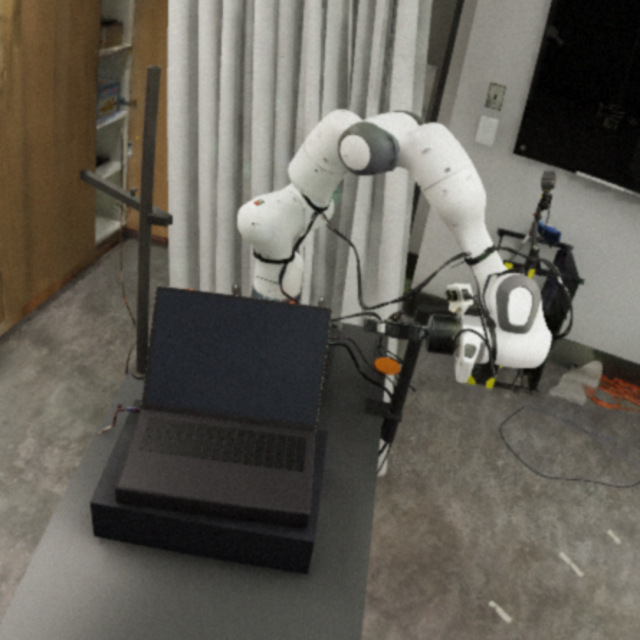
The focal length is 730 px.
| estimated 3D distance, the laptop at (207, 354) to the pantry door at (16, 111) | 1.8 m |
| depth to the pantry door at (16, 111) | 2.7 m |
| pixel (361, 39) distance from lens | 2.0 m |
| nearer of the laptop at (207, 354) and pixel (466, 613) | The laptop at (207, 354) |
